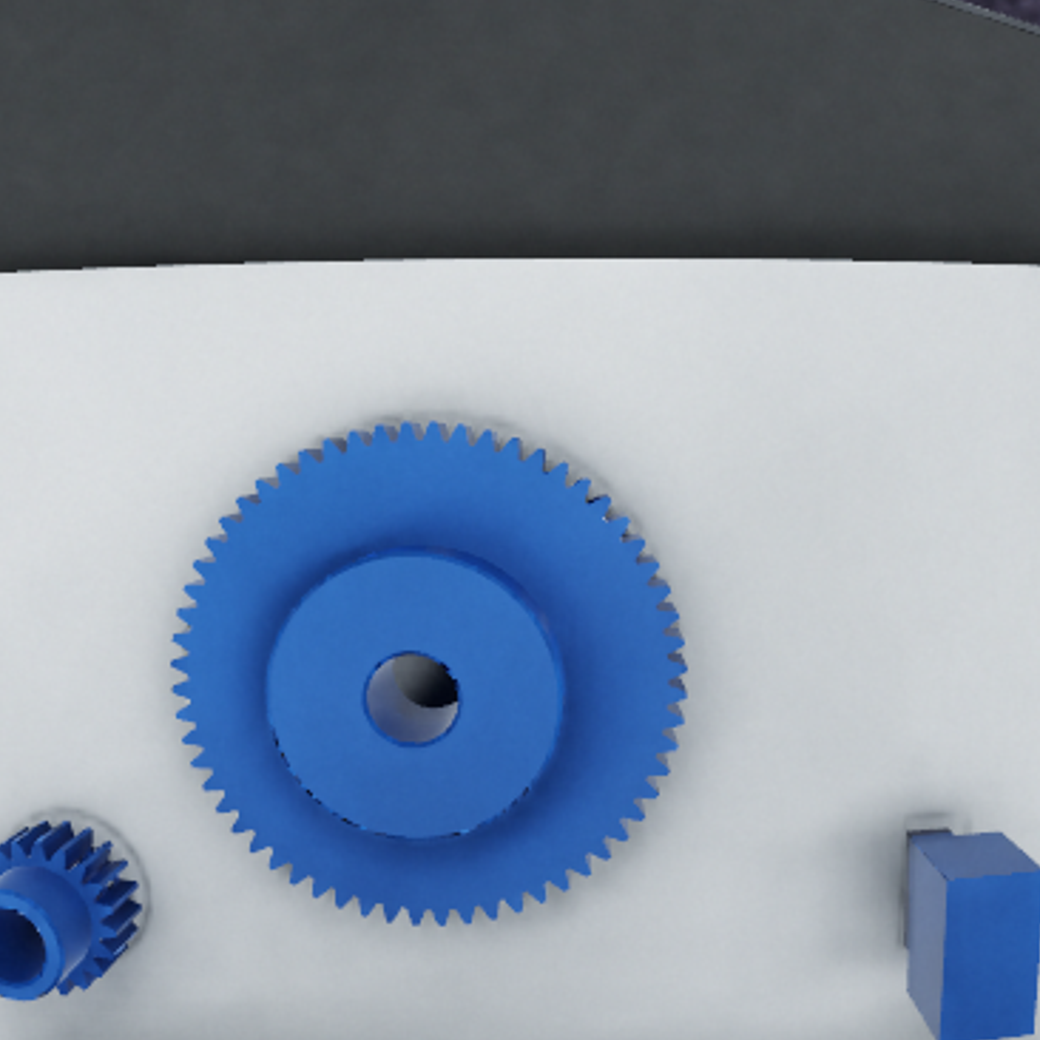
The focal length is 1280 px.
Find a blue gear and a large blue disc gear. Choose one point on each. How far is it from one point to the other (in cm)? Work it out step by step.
Blue gear: pixel (32, 893), depth ≈ 14.2 cm
Large blue disc gear: pixel (382, 518), depth ≈ 15.0 cm
Gap across the image ≈ 6.4 cm
Depth gap = 15.0 - 14.2 = 0.8 cm
Distance = √(gap across the image² + depth gap²) = √(6.4² + 0.8²) = 6.4 cm
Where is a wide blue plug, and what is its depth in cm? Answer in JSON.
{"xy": [959, 924], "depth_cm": 13.4}
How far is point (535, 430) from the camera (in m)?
0.160
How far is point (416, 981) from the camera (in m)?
0.161
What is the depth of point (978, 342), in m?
0.160
